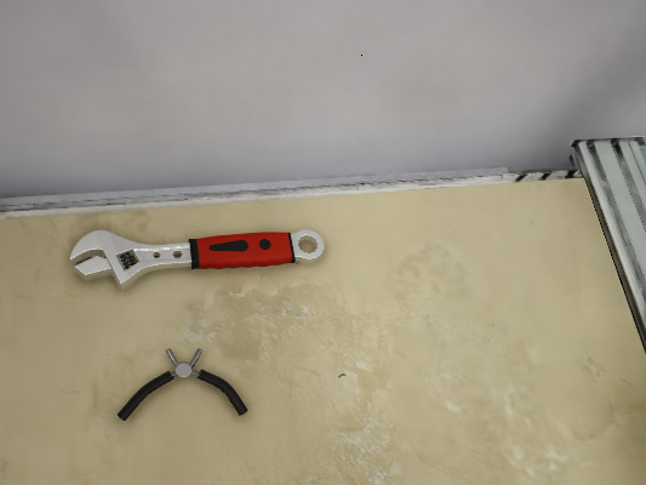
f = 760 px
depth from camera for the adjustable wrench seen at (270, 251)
769 mm
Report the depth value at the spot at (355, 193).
850 mm
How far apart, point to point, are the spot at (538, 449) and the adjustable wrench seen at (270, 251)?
317 mm
